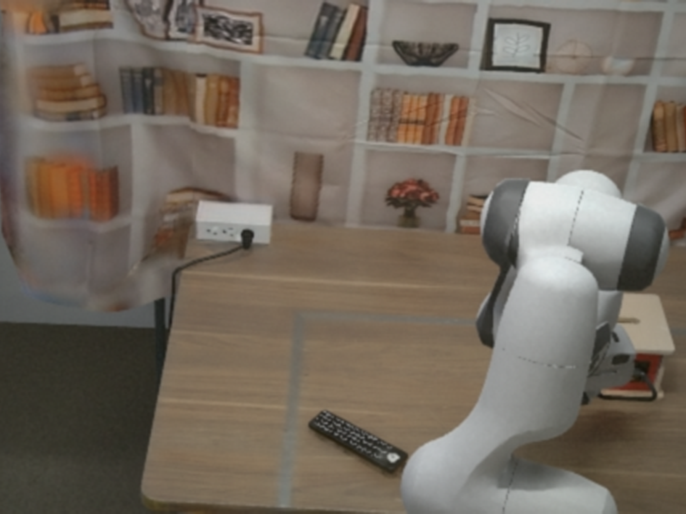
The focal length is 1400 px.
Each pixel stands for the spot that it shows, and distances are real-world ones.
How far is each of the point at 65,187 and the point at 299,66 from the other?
18.83 inches

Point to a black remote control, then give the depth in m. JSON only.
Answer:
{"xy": [371, 452], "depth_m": 2.162}

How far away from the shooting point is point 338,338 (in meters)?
2.414

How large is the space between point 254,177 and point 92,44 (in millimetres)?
392

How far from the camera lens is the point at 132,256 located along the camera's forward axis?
2.653 m

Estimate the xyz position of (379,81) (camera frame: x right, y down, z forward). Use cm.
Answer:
(6.6, -31.3, 248.9)

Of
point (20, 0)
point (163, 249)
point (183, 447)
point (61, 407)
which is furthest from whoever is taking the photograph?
point (61, 407)

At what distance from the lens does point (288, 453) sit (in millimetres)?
2179

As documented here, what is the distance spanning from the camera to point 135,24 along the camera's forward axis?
241.3cm

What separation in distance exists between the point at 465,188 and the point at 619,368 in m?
0.596

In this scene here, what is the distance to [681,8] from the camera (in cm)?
244.1

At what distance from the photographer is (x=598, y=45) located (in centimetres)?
247.0

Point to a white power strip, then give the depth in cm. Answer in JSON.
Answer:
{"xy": [212, 220], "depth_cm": 259.0}

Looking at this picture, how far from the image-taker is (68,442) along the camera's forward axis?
11.129 feet

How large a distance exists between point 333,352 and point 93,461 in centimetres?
117.0

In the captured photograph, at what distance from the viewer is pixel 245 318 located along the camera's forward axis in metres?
2.440

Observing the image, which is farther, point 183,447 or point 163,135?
point 163,135

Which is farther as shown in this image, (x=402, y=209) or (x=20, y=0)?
(x=402, y=209)

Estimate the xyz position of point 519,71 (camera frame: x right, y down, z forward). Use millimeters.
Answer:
(315, -330, 2492)
